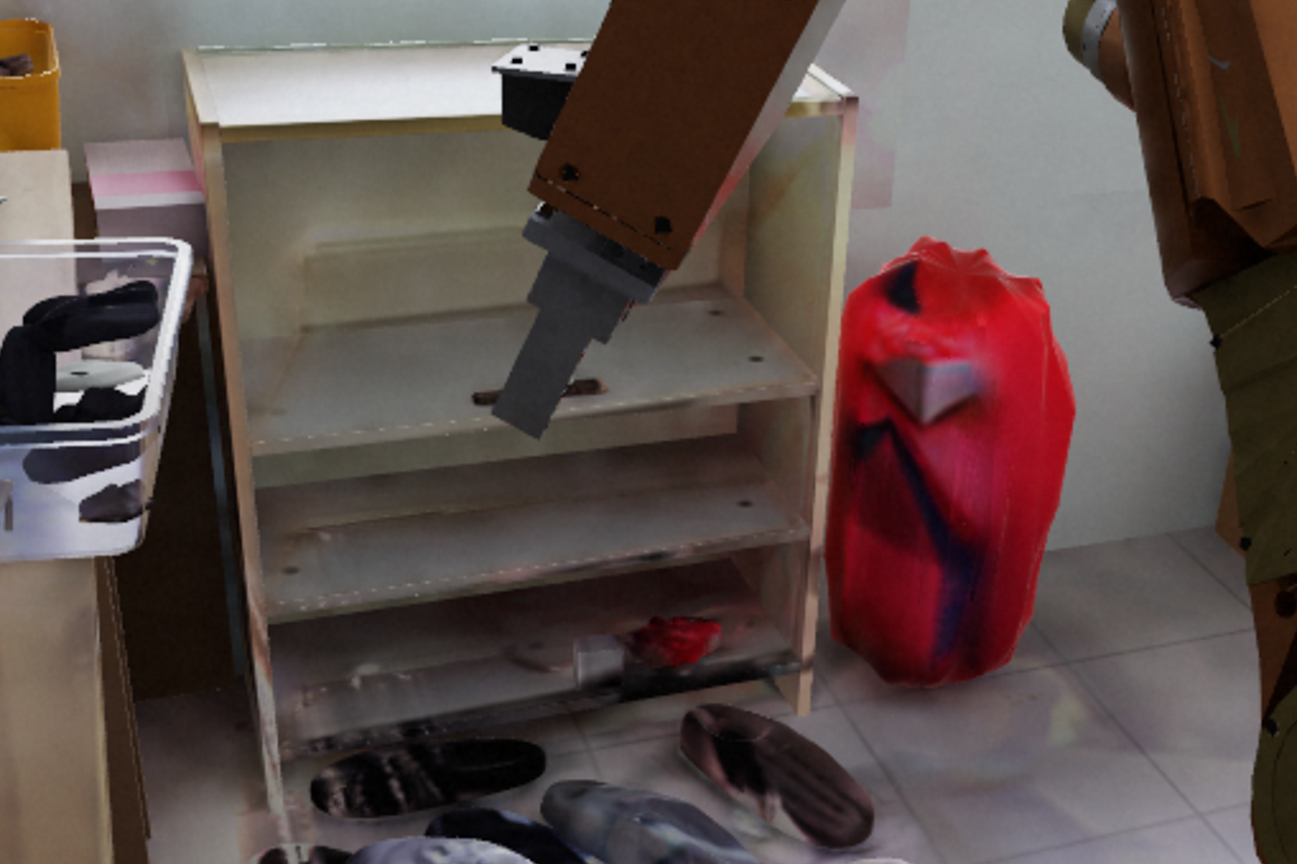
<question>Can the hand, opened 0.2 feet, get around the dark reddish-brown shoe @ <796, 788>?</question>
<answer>no</answer>
